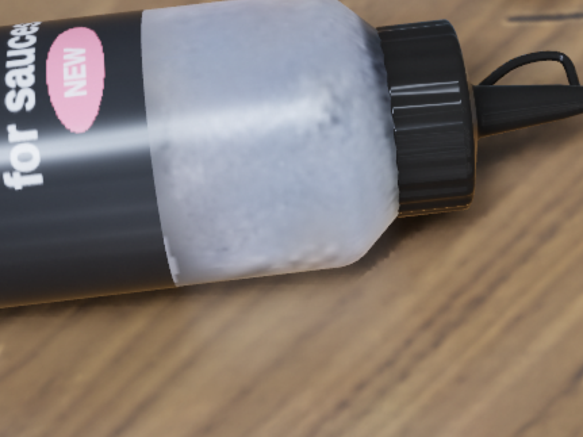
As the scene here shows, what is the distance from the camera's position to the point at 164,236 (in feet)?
1.04

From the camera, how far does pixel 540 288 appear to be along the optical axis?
353 mm

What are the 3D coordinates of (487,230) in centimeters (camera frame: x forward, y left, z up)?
(36.2, -4.7, -0.3)

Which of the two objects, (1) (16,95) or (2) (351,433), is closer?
(1) (16,95)

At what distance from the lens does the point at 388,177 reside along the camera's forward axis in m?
0.32

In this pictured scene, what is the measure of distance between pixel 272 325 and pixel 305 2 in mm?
76

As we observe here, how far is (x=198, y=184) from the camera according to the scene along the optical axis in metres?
0.31

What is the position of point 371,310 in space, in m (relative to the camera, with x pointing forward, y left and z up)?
(0.353, -0.018, -0.021)

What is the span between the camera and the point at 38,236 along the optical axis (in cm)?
31.5

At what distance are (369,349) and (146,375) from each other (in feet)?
0.17

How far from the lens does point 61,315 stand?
35.7 centimetres

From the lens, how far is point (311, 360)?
348mm

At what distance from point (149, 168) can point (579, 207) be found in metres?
0.11

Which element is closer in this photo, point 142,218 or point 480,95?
point 142,218

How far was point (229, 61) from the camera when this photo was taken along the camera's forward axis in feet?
1.03

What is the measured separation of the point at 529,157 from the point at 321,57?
0.08 meters

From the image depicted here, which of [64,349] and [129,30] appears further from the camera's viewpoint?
[64,349]

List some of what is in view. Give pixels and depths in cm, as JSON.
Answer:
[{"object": "clear grey bottle", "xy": [3, 126], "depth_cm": 31.1}]
